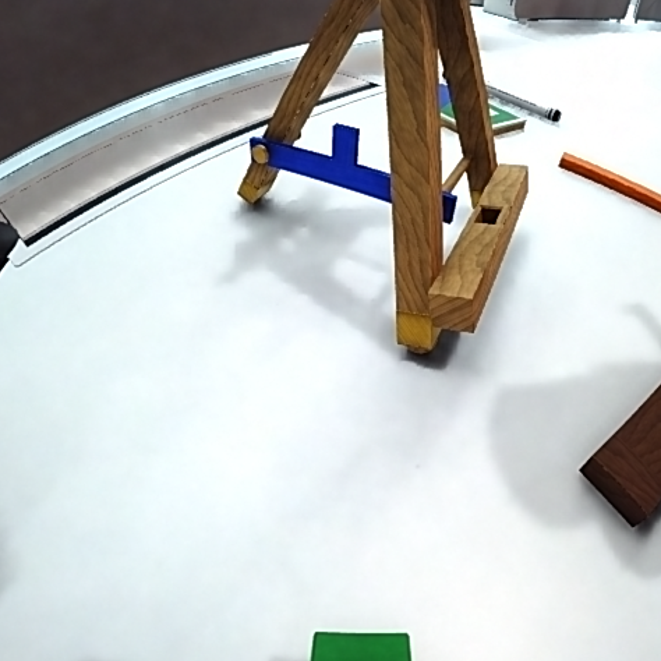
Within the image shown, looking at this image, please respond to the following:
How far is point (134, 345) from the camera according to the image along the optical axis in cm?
21.6

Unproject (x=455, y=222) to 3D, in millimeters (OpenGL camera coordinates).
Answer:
(76, 68, -285)

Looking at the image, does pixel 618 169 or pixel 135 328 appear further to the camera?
pixel 618 169

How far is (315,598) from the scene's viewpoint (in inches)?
5.56

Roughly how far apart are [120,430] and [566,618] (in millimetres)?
188

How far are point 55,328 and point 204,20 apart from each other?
351mm

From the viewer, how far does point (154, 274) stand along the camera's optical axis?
0.250 metres

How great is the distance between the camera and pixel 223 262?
255 millimetres

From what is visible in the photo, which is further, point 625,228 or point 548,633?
point 625,228

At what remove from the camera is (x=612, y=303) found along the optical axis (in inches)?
9.49

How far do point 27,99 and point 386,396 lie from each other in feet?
1.234

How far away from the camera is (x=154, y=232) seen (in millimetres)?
277

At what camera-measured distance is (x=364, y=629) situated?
134 millimetres

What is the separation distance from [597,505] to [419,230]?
131 mm

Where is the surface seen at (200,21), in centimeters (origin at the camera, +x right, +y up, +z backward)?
(-13.3, 30.5, -39.6)

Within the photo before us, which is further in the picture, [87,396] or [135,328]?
[135,328]

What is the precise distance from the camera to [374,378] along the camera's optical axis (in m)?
0.204
